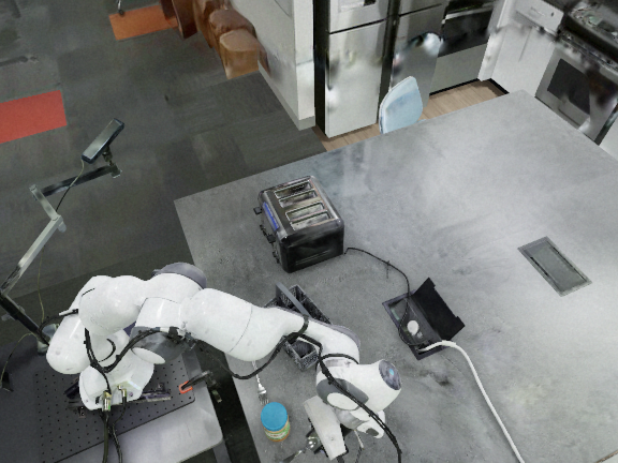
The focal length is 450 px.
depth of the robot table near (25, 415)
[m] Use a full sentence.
Looking through the camera, the robot table near (25, 415) is about 1.35 m away.
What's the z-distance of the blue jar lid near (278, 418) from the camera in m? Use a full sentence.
The blue jar lid near (278, 418) appears at a camera distance of 1.21 m.
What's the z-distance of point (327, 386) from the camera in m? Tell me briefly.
The picture puts point (327, 386) at a depth of 0.95 m.
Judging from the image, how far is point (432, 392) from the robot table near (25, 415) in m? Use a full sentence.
From point (432, 392) to the robot table near (25, 415) it is 1.24 m.
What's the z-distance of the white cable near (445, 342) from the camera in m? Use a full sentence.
The range from the camera to the white cable near (445, 342) is 1.44 m.
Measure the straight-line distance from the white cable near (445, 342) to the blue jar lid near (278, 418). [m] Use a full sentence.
The estimated distance from the blue jar lid near (278, 418) to the white cable near (445, 342) is 0.58 m.
